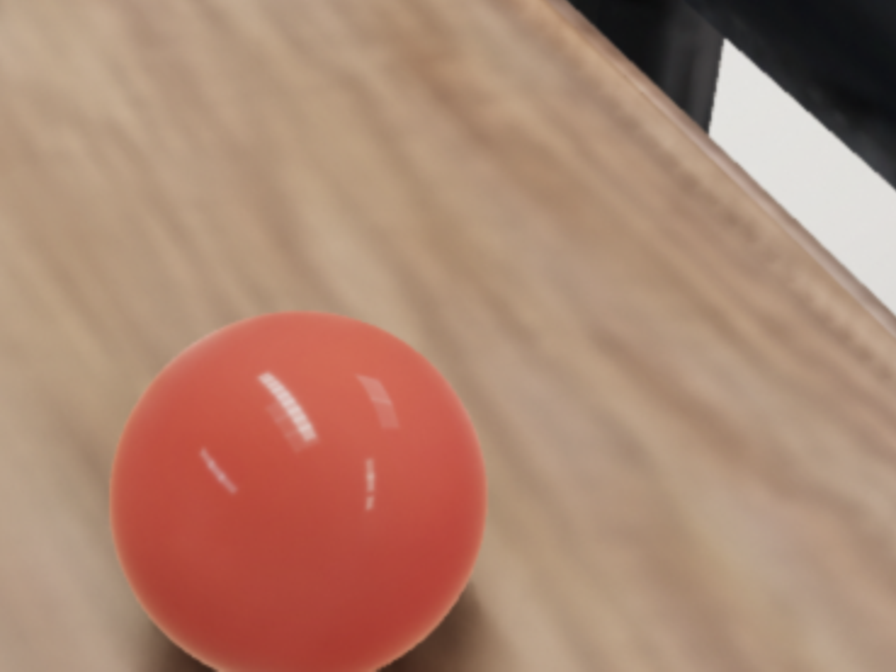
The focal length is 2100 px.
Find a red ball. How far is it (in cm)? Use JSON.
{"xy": [292, 556], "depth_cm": 23.5}
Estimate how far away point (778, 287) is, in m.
0.33
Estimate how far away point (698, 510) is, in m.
0.29
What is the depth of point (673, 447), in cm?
30.3
